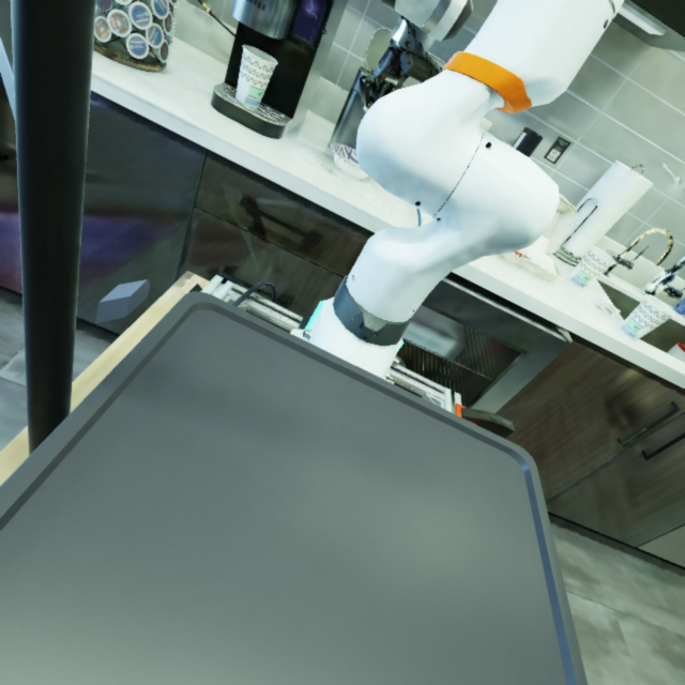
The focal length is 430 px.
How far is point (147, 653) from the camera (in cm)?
24.4
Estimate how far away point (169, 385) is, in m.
0.377
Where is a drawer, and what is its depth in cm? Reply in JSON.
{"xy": [257, 216], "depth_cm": 111.4}
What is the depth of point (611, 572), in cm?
179.0
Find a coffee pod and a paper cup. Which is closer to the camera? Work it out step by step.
Coffee pod: pixel (125, 26), depth ≈ 98.3 cm
Paper cup: pixel (657, 310), depth ≈ 116.2 cm
Compare the depths: 98.3 < 116.2
Closer to the camera: coffee pod
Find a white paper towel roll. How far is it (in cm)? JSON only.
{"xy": [607, 192], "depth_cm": 138.0}
